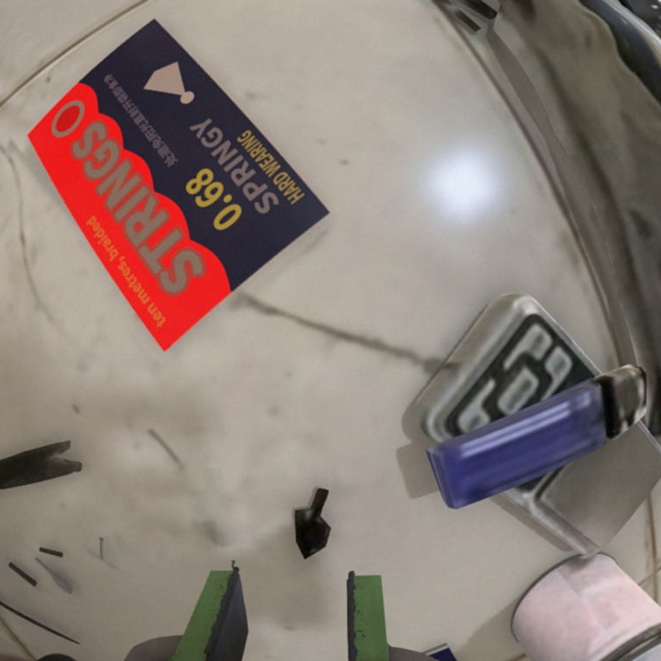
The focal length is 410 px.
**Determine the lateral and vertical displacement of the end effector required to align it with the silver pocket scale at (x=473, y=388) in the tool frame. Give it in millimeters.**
57 mm right; 51 mm up

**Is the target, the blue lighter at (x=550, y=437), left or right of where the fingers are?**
right

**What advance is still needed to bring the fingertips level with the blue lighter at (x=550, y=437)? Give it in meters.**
about 0.032 m

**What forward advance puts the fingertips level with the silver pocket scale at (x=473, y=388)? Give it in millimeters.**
about 42 mm

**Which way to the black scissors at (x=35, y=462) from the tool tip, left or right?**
left

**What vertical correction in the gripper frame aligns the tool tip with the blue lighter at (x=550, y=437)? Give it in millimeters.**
35 mm up

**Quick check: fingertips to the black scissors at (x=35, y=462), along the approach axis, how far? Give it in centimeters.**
about 5.1 cm

